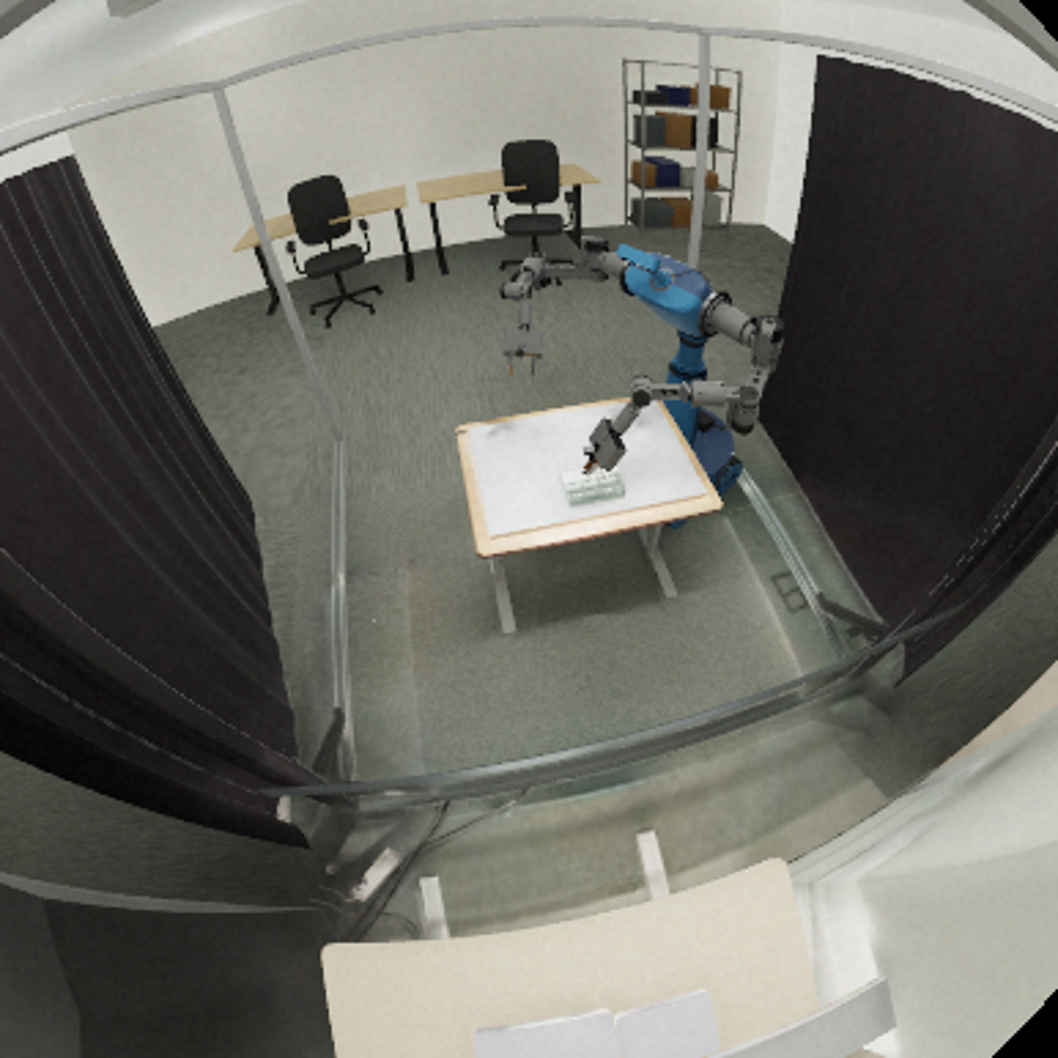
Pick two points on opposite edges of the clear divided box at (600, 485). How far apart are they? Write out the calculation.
Actual span ≈ 19.7 cm
Edge pixels: (561, 489), (624, 483)
Span in pixels = sqrt((624 - 561)^2 + (489 - 483)^2) = 63 px
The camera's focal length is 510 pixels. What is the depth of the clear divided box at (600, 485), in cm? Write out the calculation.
Distance = focal length * actual span / span in pixels = 510 * 19.7 / 63 = 159.5 cm
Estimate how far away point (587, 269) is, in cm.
181.3
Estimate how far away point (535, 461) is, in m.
1.700
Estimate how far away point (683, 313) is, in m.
1.443
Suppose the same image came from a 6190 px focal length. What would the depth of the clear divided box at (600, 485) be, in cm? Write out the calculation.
Distance = focal length * actual span / span in pixels = 6190 * 19.7 / 63 = 1935.6 cm
